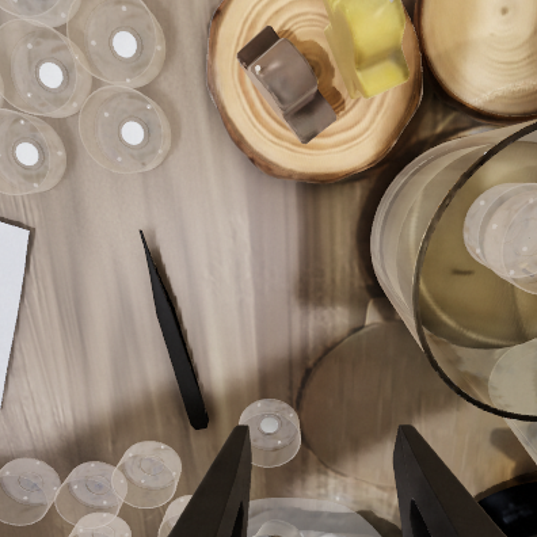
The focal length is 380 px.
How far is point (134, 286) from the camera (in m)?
0.20
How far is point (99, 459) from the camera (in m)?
0.23
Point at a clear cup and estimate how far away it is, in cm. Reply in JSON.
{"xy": [105, 120], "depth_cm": 18.0}
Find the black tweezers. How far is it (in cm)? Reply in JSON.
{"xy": [194, 398], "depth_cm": 22.0}
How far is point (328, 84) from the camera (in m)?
0.17
